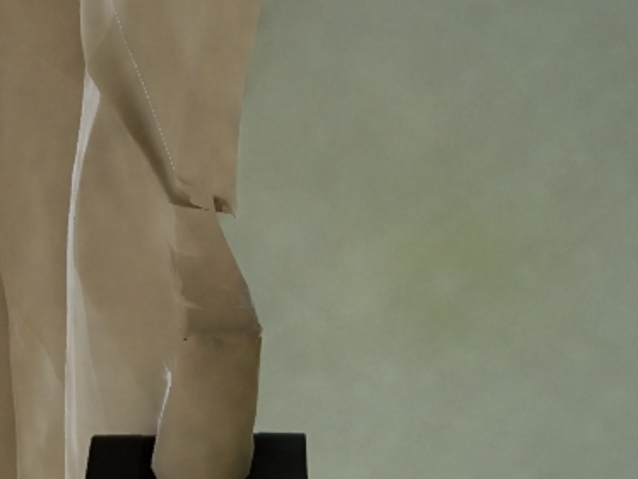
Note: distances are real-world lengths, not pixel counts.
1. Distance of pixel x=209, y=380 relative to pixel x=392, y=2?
It's about 14.5 centimeters.
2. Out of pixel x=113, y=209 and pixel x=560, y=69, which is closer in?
The nearer one is pixel x=113, y=209.
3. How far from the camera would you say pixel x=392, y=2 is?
27.7 centimeters.
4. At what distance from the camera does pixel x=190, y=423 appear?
Around 14.3 centimeters.
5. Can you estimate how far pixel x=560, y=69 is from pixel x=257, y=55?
Just about 5.4 centimeters.
